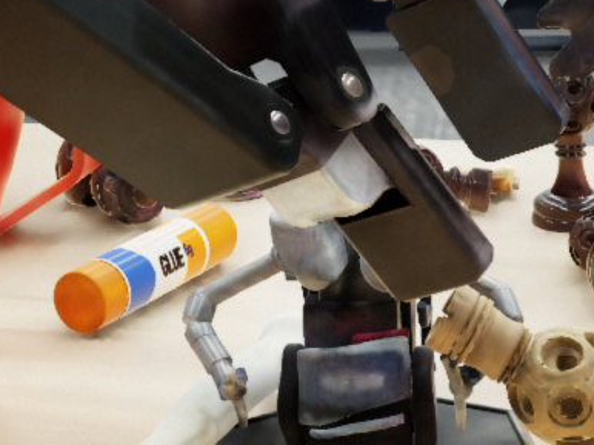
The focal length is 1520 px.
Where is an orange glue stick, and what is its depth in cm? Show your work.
Pixel: (168, 244)
Edge pixels: (117, 246), (146, 303)
Apparent size = sqrt((146 - 117)^2 + (303 - 246)^2) = 64 px
Physical size ≈ 2.0 cm
Distance from the camera = focal length * physical size / apparent size = 1520 * 2.0 / 64 = 47.5 cm
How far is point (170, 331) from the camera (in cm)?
45.8
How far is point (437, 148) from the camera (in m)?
0.695
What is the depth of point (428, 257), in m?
0.266
